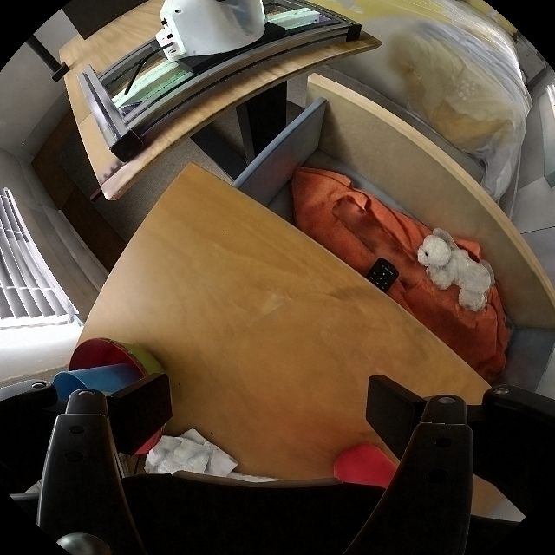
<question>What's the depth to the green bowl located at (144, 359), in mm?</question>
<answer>184 mm from the camera.</answer>
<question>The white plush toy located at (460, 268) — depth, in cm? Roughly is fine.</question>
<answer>About 34 cm from the camera.</answer>
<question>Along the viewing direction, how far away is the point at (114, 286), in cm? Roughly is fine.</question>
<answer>Estimated at 22 cm.</answer>
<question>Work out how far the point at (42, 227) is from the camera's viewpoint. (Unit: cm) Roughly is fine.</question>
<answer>Maybe 76 cm.</answer>
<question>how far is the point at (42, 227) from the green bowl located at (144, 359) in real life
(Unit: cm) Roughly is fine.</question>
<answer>I get 124 cm.</answer>
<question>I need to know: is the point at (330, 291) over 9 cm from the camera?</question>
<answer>Yes.</answer>
